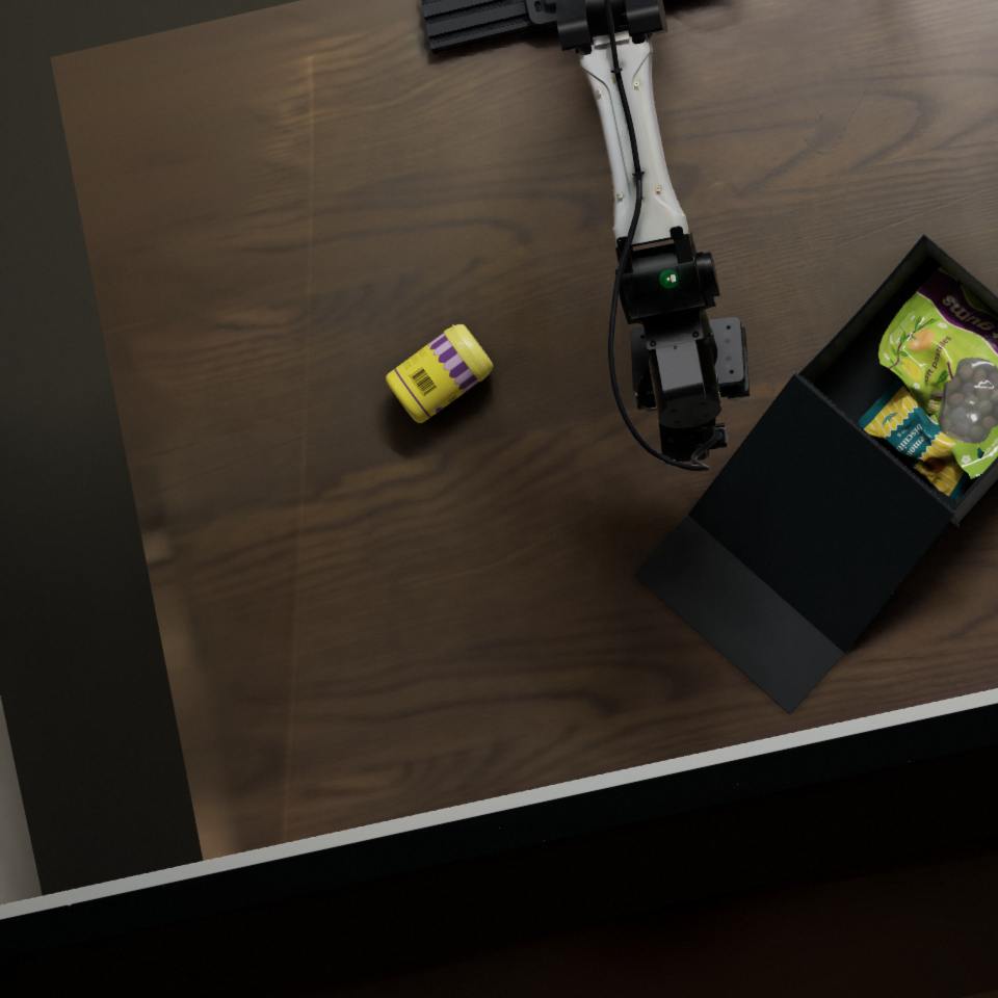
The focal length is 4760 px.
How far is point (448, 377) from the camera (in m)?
4.532
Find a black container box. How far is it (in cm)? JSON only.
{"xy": [762, 524], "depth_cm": 451.1}
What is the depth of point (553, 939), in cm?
411.1
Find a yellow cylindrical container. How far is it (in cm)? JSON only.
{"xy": [422, 391], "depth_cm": 453.1}
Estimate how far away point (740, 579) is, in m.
4.525
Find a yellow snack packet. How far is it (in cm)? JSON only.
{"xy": [922, 442], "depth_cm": 449.6}
